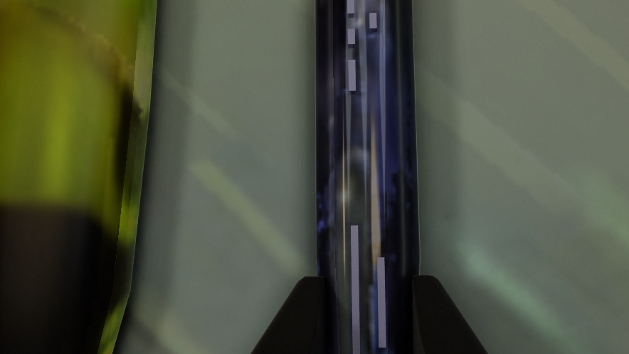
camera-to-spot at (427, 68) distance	5.0 inches
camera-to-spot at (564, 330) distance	4.8 inches
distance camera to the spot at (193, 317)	4.9 inches
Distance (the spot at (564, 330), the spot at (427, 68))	1.7 inches
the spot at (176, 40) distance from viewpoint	5.1 inches
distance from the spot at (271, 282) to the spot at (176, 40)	1.6 inches
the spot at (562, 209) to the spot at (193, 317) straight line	2.2 inches
